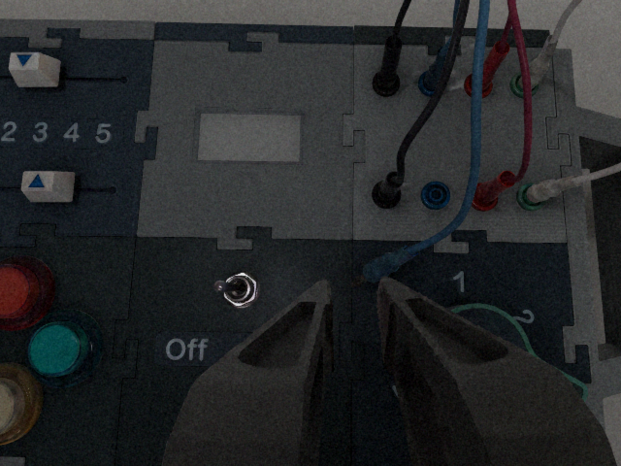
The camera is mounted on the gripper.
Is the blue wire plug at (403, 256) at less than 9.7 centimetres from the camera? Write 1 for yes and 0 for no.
0

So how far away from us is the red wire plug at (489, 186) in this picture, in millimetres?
The camera is 189 millimetres from the red wire plug at (489, 186).

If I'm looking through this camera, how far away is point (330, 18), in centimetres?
Maybe 32.5 centimetres.

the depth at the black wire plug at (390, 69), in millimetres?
The depth is 200 millimetres.

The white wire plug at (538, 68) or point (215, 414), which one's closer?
Point (215, 414) is closest.

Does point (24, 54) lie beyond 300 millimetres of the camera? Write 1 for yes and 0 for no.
0

